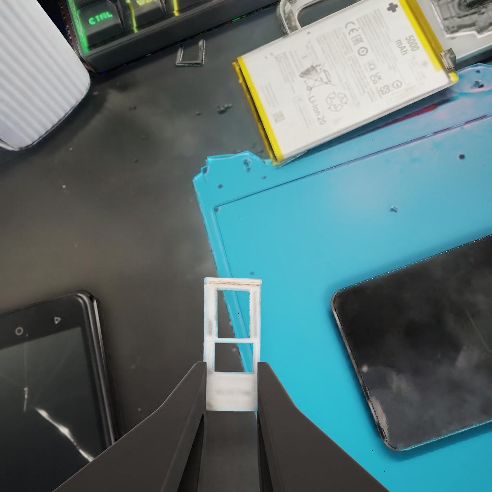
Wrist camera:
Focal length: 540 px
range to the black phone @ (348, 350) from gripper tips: 10 centimeters
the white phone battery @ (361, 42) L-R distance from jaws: Right: 6 centimeters
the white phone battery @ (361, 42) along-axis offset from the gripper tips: 17 centimeters
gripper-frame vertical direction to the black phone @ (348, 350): Down
